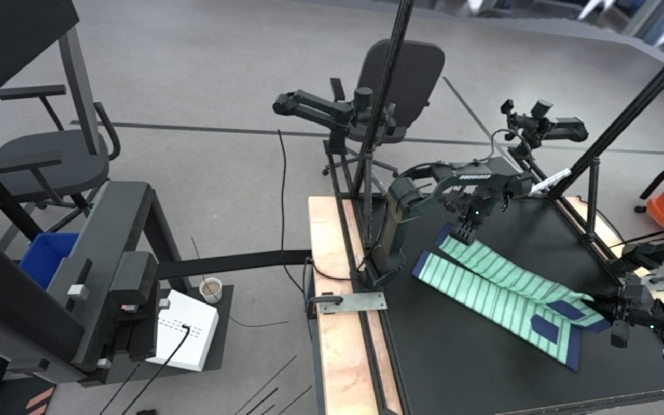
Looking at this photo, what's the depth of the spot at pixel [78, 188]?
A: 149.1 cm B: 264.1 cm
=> A
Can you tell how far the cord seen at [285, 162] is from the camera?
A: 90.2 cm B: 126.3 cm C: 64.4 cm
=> A
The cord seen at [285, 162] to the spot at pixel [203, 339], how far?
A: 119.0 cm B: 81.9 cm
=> B
